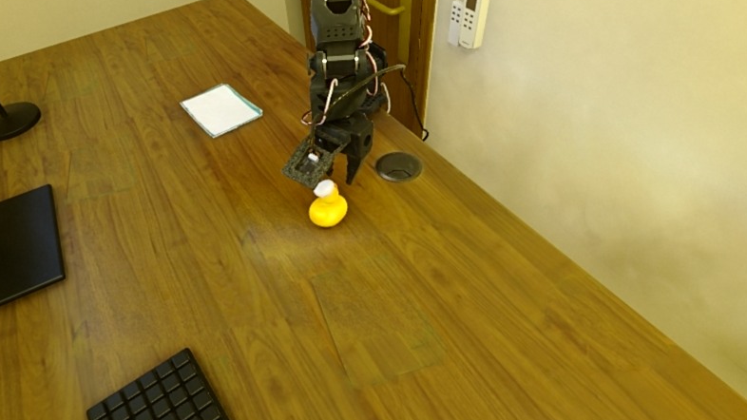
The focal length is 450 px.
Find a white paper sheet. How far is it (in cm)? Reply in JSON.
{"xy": [214, 114], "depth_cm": 83.3}
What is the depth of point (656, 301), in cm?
100.2
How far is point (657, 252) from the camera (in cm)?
95.0
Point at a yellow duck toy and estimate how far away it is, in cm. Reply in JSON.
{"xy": [324, 206], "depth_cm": 60.4}
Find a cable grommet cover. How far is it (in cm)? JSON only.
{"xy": [408, 164], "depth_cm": 68.4}
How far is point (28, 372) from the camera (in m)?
0.52
